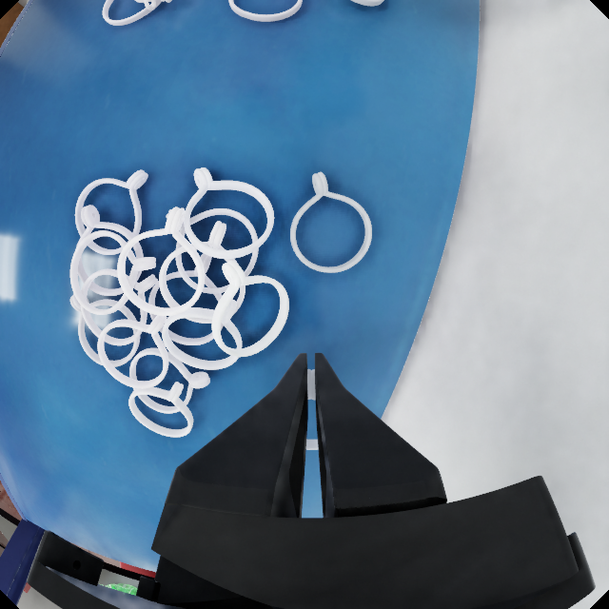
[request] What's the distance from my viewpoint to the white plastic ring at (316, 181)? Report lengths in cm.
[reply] Approximately 13.6 cm.
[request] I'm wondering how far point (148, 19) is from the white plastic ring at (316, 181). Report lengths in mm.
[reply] That's roughly 169 mm.
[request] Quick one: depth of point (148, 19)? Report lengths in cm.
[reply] Point (148, 19) sits about 10.1 cm away.
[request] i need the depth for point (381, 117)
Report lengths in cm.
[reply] About 14.1 cm.
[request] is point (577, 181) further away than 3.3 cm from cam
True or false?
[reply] true
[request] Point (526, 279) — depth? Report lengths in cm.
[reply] Maybe 10.5 cm.
